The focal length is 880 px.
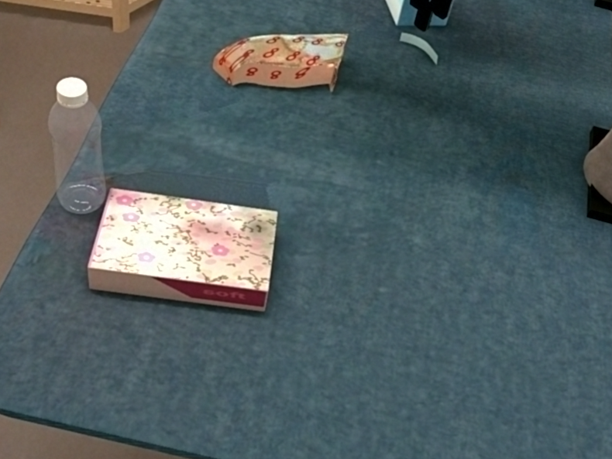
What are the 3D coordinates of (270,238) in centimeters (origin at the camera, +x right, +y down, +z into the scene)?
(-4.0, 1.0, 99.0)

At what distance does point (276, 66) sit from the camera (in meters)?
1.185

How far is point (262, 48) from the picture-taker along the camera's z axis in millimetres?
1197

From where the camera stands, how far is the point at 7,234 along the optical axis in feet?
6.271

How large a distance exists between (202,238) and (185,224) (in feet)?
0.089

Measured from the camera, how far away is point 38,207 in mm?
1972

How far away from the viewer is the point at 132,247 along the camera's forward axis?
0.956 meters

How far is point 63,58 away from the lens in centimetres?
229.7

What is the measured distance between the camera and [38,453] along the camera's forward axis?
161.0 cm

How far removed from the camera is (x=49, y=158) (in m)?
2.069

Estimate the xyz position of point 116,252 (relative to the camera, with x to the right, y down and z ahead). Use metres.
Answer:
(-0.203, 0.025, 0.949)
